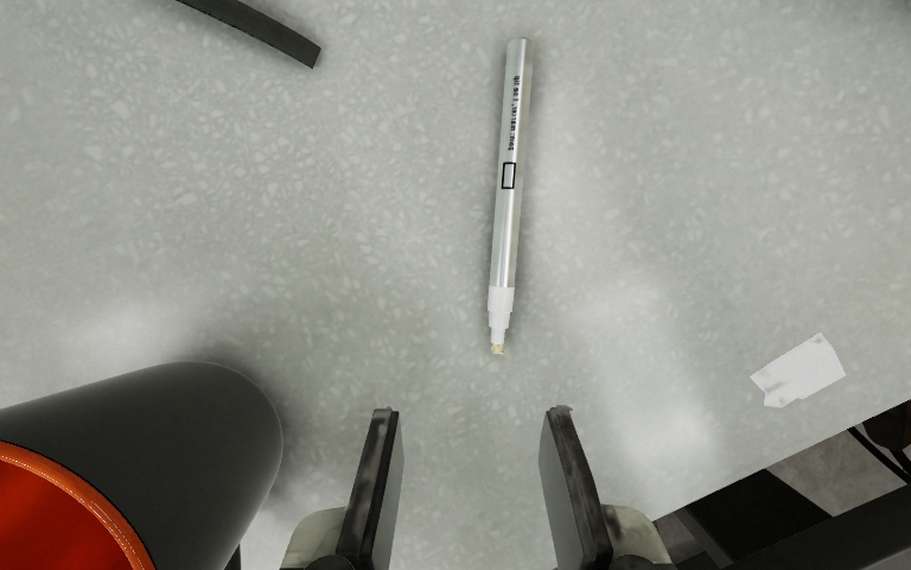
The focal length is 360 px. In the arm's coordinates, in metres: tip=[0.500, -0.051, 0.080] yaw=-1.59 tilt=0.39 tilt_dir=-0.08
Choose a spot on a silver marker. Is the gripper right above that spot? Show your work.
Silver marker: at (502, 280)
Spot straight below the gripper: (463, 368)
Offset right in the image: about 0.016 m
Offset up in the image: about 0.041 m
Image right, in the arm's axes = (cos(yaw), sin(yaw)) = (cos(-1.59), sin(-1.59)) = (-0.019, -1.000)
Image up, in the arm's axes = (-sin(yaw), cos(yaw)) = (1.000, -0.019)
Move = offset right * image right + offset up * image up = 0.016 * (-0.019, -1.000) + 0.041 * (1.000, -0.019) = (0.041, -0.017) m
Goal = tip + move = (0.500, -0.051) + (0.041, -0.017) = (0.541, -0.068) m
Distance to move = sqrt(0.041^2 + (-0.017)^2) = 0.044 m
Lined up (within 0.02 m)? 0.044 >= 0.02, so no
